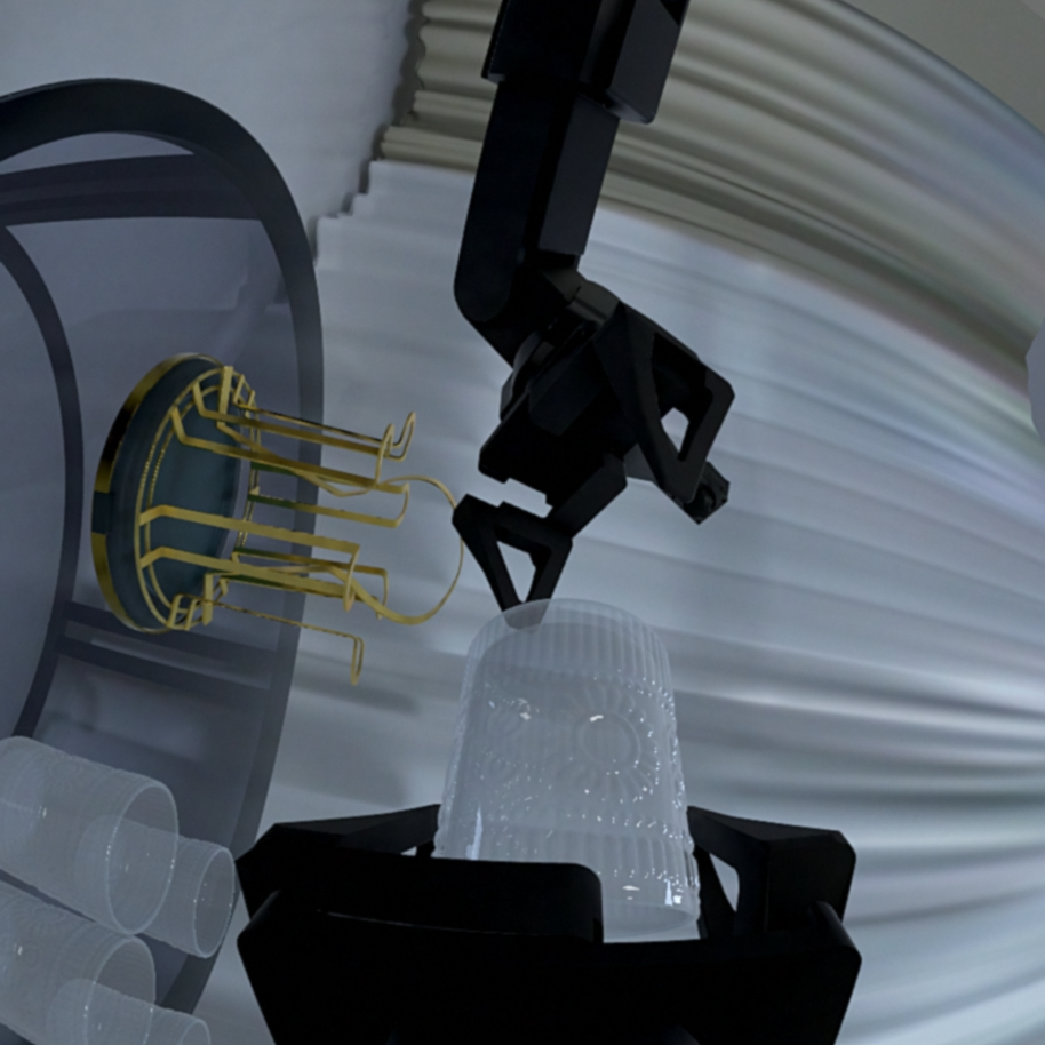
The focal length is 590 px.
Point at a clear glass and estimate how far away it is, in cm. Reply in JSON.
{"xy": [608, 778], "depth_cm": 14.6}
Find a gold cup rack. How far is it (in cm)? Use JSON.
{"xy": [137, 395], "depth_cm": 26.6}
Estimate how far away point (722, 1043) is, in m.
0.07
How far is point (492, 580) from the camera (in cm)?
27.7
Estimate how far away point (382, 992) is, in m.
0.07
